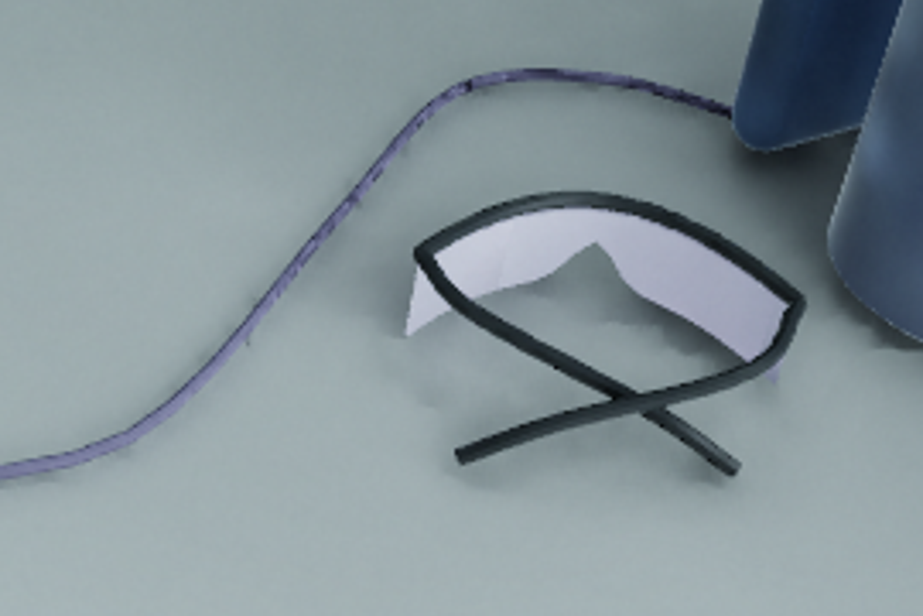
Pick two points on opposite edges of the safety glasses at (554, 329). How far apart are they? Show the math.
Real span ≈ 8.5 cm
Edges: (407, 322), (792, 341)
Apparent span = √((792 - 407)² + (341 - 322)²) = 385 px
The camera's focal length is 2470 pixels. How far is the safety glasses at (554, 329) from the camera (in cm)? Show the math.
Depth = focal length · real span / apparent span = 2470 · 8.5 / 385 = 54.5 cm
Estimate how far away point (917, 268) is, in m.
0.563
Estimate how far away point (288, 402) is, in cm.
54.0
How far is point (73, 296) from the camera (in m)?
0.563
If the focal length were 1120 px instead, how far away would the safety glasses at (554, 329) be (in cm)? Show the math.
Depth = focal length · real span / apparent span = 1120 · 8.5 / 385 = 24.7 cm
